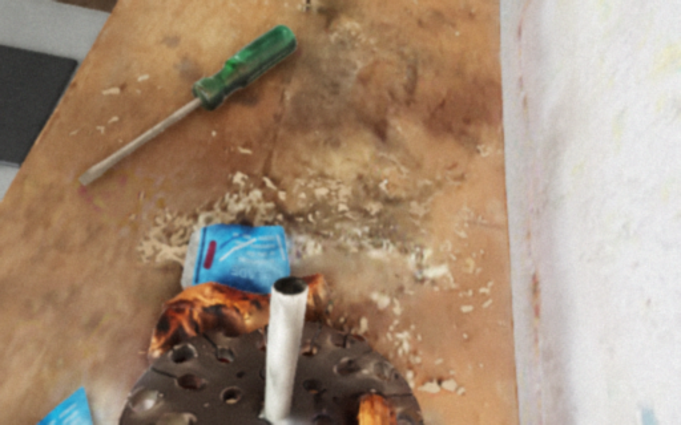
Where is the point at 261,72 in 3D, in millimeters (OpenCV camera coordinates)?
(-63, -111, 360)

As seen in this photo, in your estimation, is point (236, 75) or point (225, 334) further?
point (236, 75)

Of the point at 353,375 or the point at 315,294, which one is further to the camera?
the point at 315,294

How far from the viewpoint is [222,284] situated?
274mm

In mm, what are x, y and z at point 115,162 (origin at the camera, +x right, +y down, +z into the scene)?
(-151, -33, 304)

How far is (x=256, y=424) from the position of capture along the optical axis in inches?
8.11

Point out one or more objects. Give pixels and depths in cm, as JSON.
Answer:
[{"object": "green handled screwdriver", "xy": [272, 44], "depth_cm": 35.8}, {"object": "black perforated stator disk", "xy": [249, 376], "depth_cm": 23.2}]

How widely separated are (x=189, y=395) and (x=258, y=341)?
0.052 metres

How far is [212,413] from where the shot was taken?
0.208 m

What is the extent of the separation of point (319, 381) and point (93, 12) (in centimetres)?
77.9

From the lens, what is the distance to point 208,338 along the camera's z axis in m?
0.256

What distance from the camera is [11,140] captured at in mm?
621

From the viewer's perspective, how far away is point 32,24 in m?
0.722

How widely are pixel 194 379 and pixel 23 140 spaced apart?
56.6 centimetres

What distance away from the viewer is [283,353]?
0.193m

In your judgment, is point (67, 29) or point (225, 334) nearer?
point (225, 334)

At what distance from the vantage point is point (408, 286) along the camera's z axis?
12.05 inches

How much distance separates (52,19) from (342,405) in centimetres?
80.3
